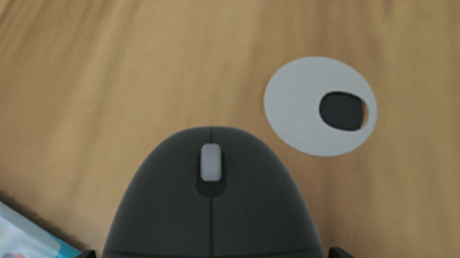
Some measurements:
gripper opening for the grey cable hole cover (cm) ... 6.8
